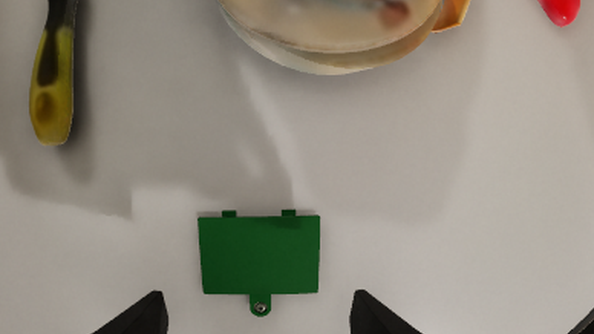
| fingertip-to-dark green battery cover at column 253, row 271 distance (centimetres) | 2.8 |
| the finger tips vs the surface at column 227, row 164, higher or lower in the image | lower |
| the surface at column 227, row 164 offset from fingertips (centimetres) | 1.2 left, then 3.2 up, then 4.1 forward |
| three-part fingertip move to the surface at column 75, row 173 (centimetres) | 7.7 left, then 2.7 up, then 4.1 forward |
